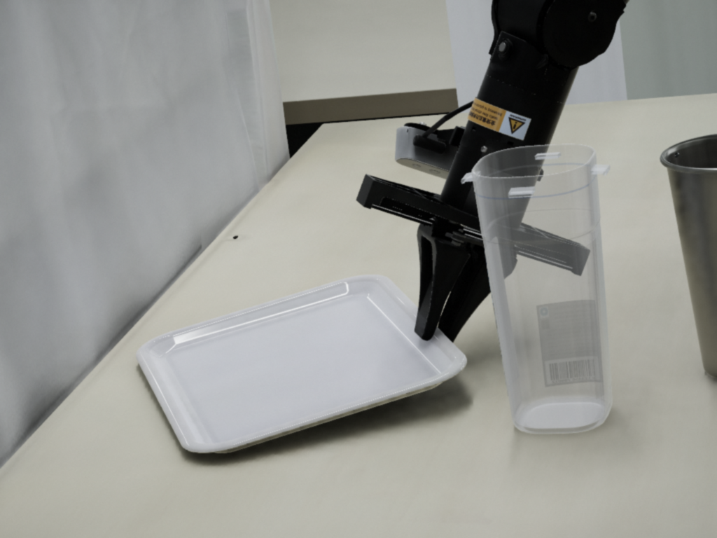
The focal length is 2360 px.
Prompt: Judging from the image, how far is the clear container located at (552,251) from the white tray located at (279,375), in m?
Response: Roughly 0.27 m.

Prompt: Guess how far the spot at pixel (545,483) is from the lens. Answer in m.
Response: Roughly 1.39 m.

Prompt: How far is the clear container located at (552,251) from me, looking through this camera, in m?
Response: Roughly 1.42 m.

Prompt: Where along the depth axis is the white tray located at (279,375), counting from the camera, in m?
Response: Roughly 1.62 m.

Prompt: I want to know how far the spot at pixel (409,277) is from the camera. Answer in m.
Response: Roughly 1.83 m.

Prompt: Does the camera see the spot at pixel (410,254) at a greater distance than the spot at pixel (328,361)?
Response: Yes.

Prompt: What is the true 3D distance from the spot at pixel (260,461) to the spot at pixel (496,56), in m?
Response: Roughly 0.31 m.

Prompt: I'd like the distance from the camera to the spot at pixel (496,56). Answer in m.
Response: Roughly 1.57 m.

